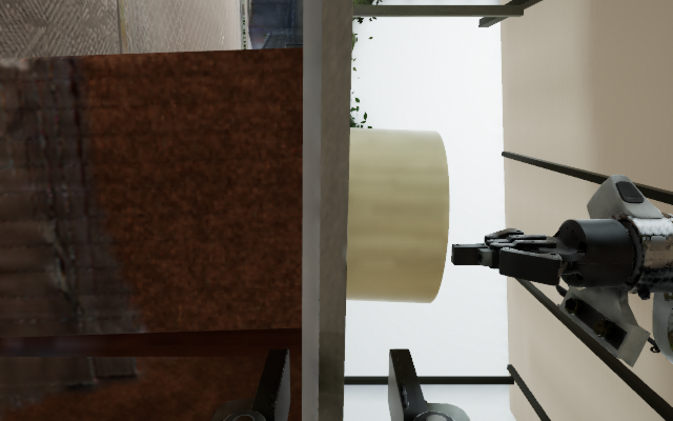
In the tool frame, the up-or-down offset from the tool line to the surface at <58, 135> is 7.6cm up.
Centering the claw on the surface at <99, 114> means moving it 15.3cm to the left and 8.9cm up.
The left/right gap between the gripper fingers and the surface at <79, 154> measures 16.9cm to the left.
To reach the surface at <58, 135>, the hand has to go left.
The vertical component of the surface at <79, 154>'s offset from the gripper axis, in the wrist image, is 6.3cm up.
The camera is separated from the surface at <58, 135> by 30.4cm.
